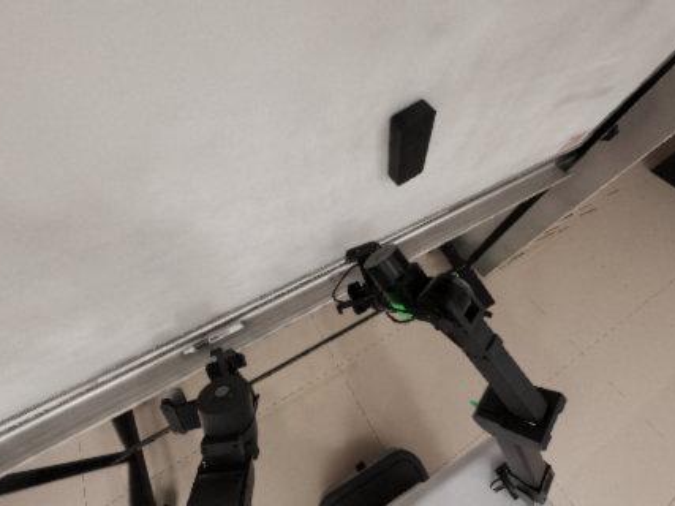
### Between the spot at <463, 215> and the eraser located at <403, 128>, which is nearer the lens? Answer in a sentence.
Of the eraser located at <403, 128> and the spot at <463, 215>, the camera is closer to the eraser located at <403, 128>.

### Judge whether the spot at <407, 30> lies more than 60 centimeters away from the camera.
No

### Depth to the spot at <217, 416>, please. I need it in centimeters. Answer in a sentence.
By my estimate, the spot at <217, 416> is 31.0 centimeters from the camera.

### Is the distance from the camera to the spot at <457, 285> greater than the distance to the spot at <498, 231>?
No

